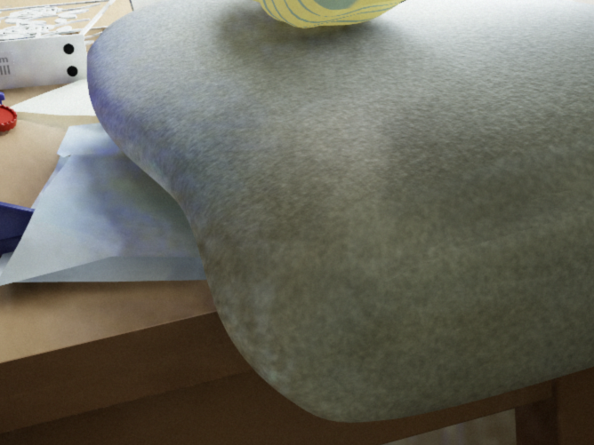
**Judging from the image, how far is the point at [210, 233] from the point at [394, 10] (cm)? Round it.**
23 centimetres

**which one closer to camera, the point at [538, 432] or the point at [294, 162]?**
The point at [294, 162]

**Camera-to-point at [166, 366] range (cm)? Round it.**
67 centimetres

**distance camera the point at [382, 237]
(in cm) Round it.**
58 centimetres

